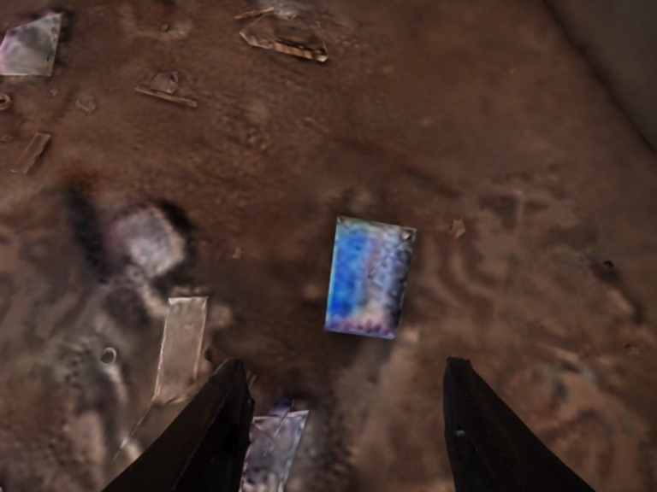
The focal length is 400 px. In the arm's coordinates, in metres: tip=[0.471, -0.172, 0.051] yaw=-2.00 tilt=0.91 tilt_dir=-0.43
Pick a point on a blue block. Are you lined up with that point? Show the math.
Blue block: pixel (362, 244)
Where the gripper would land if it went straight down: (344, 375)
Gap right in the image ≈ 0.006 m
Gap up in the image ≈ 0.040 m
Image right, in the arm's axes = (cos(yaw), sin(yaw)) = (cos(-2.00), sin(-2.00)) = (-0.416, -0.909)
Image up, in the arm's axes = (-sin(yaw), cos(yaw)) = (0.909, -0.416)
Move = gap right × image right + gap up × image up = 0.006 × (-0.416, -0.909) + 0.040 × (0.909, -0.416) = (0.034, -0.022) m
Goal = tip + move = (0.471, -0.172) + (0.034, -0.022) = (0.505, -0.194) m
Length of the move = √(0.034² + (-0.022)²) = 0.040 m
Lined up (within 0.02 m)? 0.040 ≥ 0.02, so no
